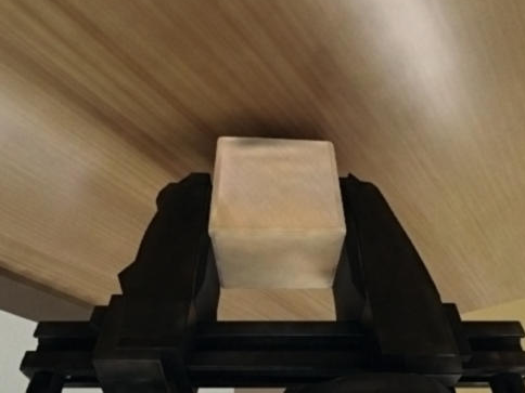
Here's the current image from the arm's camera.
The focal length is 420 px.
Operator: What would you say the width of the wooden cube @ (286, 215) is? Reply in plain English.
Robot: About 0.030 m, judging by the image.
Operator: How far away does the wooden cube @ (286, 215) sit from the point where this was shot? Reply in plain English.
Robot: 0.094 m or so.
